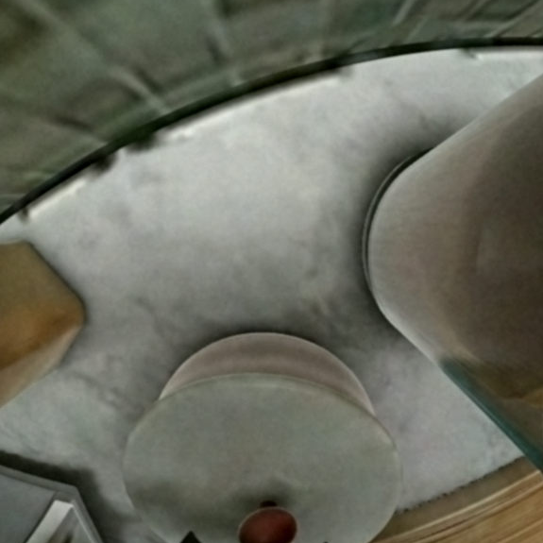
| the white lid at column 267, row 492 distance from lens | 11 cm. |
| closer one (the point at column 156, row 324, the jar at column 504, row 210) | The jar at column 504, row 210. |
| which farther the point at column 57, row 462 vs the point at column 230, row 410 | The point at column 57, row 462. |
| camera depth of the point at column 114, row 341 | 17 cm. |
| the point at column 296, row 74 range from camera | 14 cm. |
